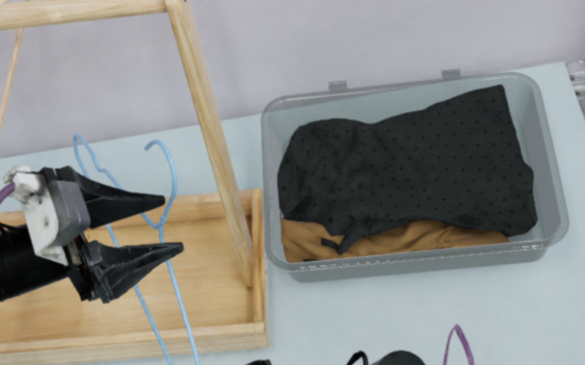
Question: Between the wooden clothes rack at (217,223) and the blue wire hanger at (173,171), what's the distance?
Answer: About 0.7 meters.

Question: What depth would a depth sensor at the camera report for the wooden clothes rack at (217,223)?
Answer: About 1.6 meters.

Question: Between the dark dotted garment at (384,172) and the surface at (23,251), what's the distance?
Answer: About 0.7 meters.

